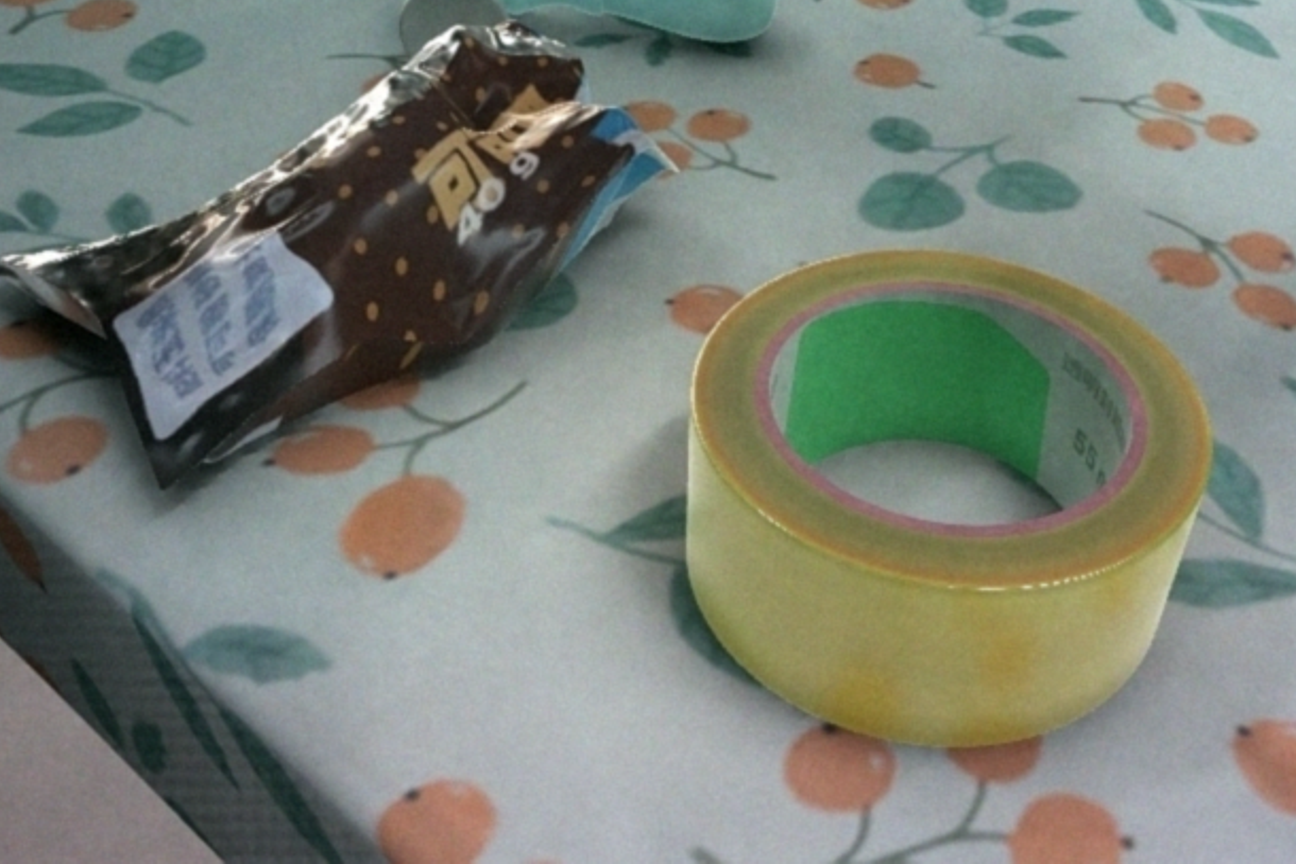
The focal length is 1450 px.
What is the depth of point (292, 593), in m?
0.301
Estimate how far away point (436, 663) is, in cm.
29.1
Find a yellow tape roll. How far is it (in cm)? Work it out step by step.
Position in the image: (995, 669)
Opposite edges: (690, 416), (1174, 577)
Span in the image = √((1174 - 690)² + (577 - 416)²) = 510 px
Physical span ≈ 9.7 cm
Distance = focal length · physical span / span in the image = 1450 · 9.7 / 510 = 27.6 cm
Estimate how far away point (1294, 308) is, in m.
0.401
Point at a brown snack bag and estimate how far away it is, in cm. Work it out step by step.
Position in the image: (436, 226)
Opposite edges: (115, 365), (622, 108)
Span in the image = √((622 - 115)² + (365 - 108)²) = 568 px
Physical span ≈ 13.9 cm
Distance = focal length · physical span / span in the image = 1450 · 13.9 / 568 = 35.5 cm
